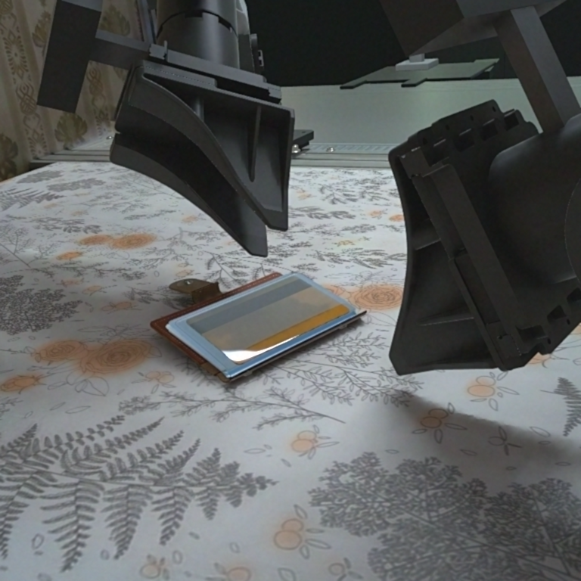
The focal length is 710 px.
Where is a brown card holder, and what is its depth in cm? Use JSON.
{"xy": [195, 336], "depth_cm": 40.6}
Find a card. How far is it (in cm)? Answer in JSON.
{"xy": [255, 353], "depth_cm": 39.2}
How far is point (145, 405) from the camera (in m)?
0.37
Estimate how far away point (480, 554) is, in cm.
25.6
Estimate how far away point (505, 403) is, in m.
0.34
